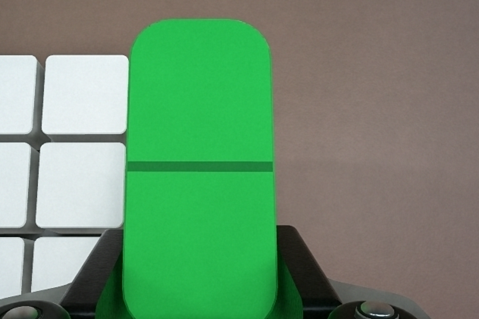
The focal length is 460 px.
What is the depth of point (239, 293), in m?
0.079
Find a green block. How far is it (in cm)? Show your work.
Location: (175, 286)
Endpoints: (125, 177), (274, 177)
Apparent span = 274 - 125 = 149 px
Actual span ≈ 2.7 cm
Distance from the camera = focal length · actual span / apparent span = 460 · 2.7 / 149 = 8.3 cm
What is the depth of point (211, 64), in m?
0.087
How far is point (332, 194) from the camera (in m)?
0.178
